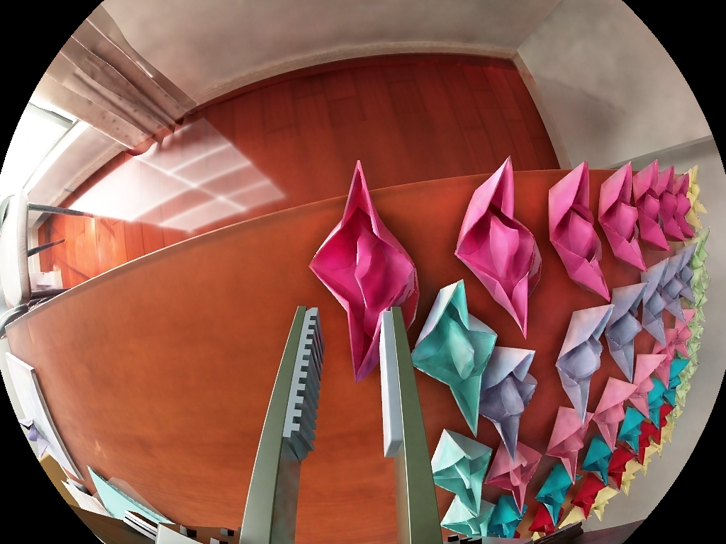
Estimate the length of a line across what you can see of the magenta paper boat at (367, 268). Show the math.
True size ≈ 3.6 cm
Opposite edges: (325, 285), (407, 252)
Size in pixels = sqrt((407 - 325)^2 + (285 - 252)^2) = 88 px
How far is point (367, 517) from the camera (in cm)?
12.7
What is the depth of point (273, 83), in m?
0.805
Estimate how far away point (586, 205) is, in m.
0.104
